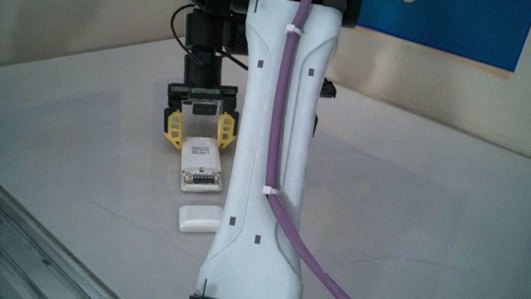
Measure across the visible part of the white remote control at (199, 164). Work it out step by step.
True span ≈ 5.4 cm
Endpoints: (181, 164), (220, 164)
Span in the image = 220 - 181 = 39 px
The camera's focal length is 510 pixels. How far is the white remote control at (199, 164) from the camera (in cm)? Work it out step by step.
Depth = focal length * true span / span in the image = 510 * 5.4 / 39 = 70.6 cm
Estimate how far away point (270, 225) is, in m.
0.30
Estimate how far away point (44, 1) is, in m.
1.07
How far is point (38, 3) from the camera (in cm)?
105.8
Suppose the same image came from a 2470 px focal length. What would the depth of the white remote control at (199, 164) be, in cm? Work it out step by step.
Depth = focal length * true span / span in the image = 2470 * 5.4 / 39 = 342.0 cm
